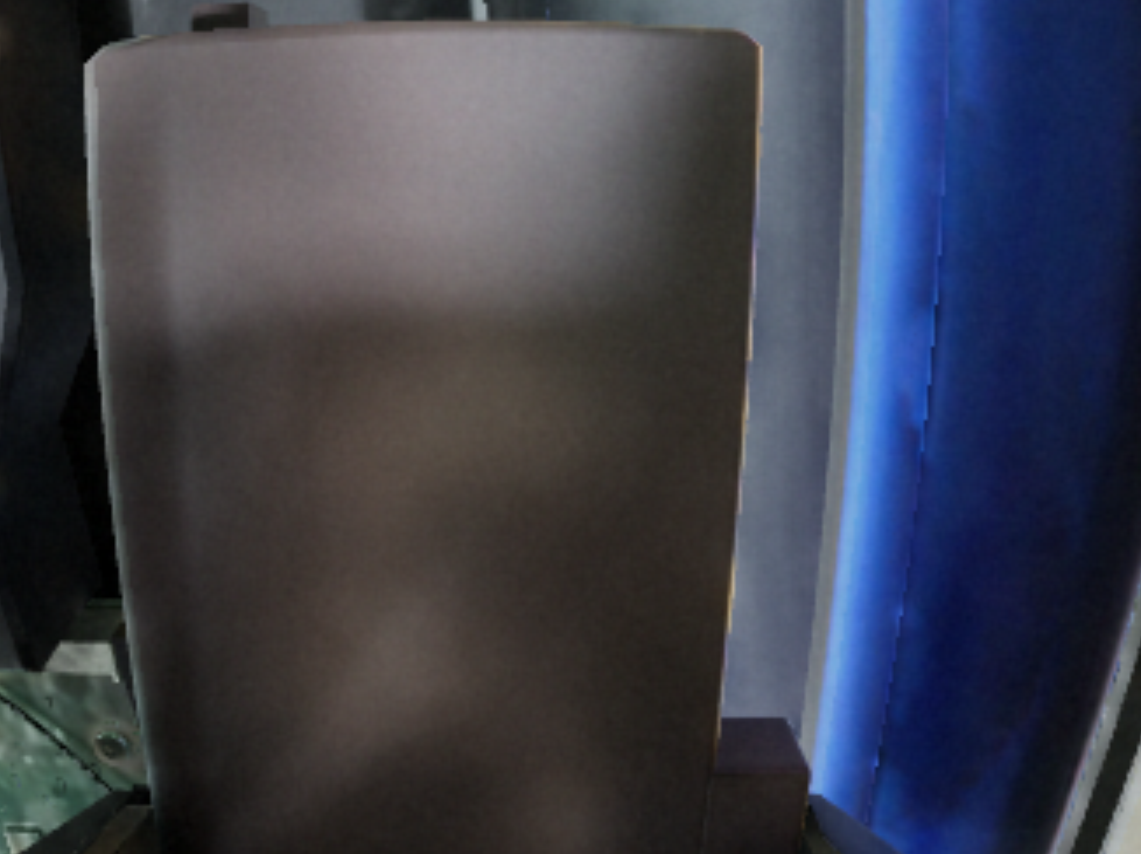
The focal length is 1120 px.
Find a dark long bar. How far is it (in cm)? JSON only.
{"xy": [309, 516], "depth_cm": 7.3}
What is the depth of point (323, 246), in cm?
6.7
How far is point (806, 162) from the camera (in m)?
0.12
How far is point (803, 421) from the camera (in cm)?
13.8
